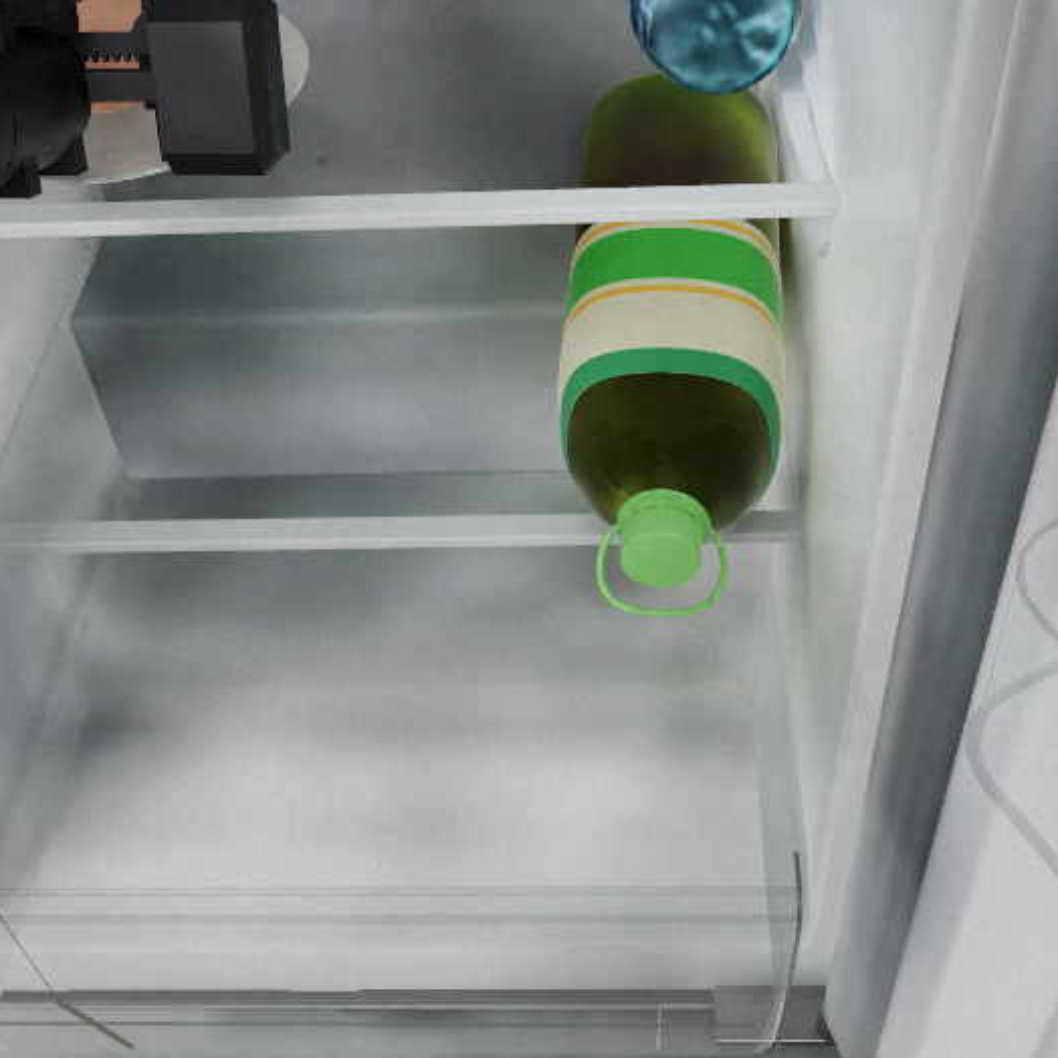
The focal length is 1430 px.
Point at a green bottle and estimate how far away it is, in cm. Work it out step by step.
Location: (632, 406)
Endpoints: (559, 417), (784, 417)
Span in pixels = 784 - 559 = 225 px
Physical span ~ 9.8 cm
Depth = focal length * physical span / span in pixels = 1430 * 9.8 / 225 = 62.3 cm
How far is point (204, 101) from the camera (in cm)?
49.7
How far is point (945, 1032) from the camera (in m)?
0.478
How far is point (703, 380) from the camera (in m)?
0.595
